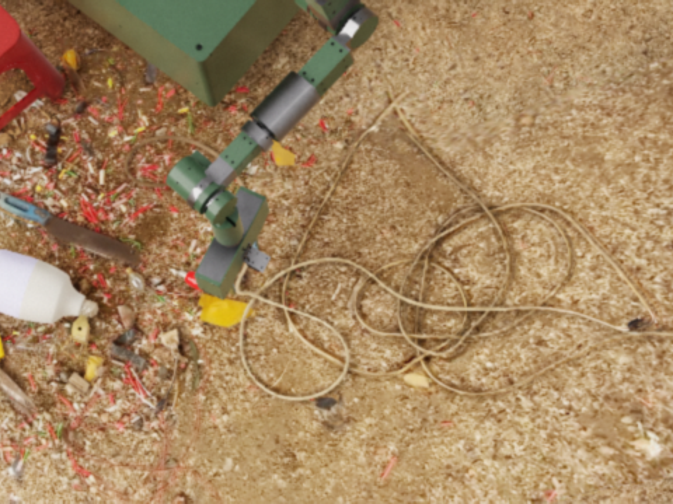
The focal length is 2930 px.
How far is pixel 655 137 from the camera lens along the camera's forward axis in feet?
14.946

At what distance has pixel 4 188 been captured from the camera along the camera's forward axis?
4593 mm

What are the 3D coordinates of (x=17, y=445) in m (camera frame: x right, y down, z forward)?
(-0.486, 0.296, 4.461)

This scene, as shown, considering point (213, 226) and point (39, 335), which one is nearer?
point (213, 226)

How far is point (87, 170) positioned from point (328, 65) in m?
0.560

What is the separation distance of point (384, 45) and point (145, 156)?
41.7 centimetres

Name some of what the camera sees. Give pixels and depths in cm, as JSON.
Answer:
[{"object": "brown cable", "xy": [642, 322], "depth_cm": 444.5}, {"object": "large white light bulb", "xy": [42, 303], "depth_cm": 444.6}, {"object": "knife", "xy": [114, 247], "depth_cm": 454.5}]

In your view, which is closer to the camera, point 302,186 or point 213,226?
point 213,226

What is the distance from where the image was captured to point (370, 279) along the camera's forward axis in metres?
4.510

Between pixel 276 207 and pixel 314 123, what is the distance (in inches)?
5.92

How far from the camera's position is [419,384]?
14.610 feet

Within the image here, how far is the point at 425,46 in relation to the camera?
462.2 centimetres

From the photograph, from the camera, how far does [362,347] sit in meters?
4.477

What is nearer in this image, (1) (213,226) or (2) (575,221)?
(1) (213,226)

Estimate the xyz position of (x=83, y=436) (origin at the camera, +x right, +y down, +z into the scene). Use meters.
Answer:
(-0.385, 0.281, 4.459)

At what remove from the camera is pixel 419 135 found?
457.5cm

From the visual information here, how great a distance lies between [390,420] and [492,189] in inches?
15.73

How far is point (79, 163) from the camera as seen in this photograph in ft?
15.086
